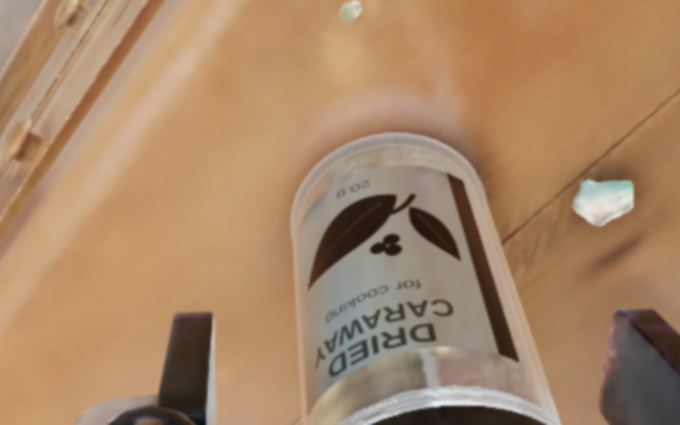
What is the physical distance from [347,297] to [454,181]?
3.9cm

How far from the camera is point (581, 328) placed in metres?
0.228

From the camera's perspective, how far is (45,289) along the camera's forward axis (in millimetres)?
208

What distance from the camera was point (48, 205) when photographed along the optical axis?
20.4 centimetres

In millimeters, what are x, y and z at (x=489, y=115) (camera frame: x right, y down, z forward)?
(31, -19, 190)

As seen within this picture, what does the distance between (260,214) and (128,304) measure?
1.65 inches

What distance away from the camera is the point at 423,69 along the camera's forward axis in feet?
0.600

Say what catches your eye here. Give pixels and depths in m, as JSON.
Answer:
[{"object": "black lidded spice jar", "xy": [409, 208], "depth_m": 0.166}, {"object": "small white chunk", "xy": [589, 205], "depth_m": 0.198}]

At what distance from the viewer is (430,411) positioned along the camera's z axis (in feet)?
0.410

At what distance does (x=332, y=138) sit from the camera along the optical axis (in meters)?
0.190

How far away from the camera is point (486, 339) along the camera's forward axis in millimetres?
140

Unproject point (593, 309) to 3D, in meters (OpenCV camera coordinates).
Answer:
(0.063, 0.025, 0.225)

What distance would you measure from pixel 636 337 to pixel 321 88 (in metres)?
0.077

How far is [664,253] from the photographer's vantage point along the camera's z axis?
216 millimetres
